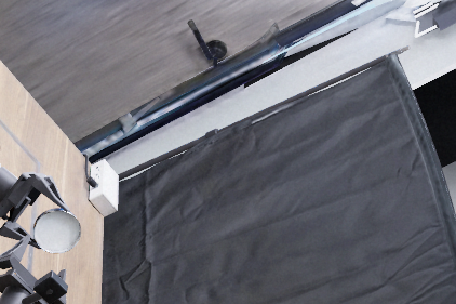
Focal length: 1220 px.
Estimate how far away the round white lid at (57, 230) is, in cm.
220.6
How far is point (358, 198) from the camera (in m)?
2.82
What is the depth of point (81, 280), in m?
2.85
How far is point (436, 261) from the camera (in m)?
2.54
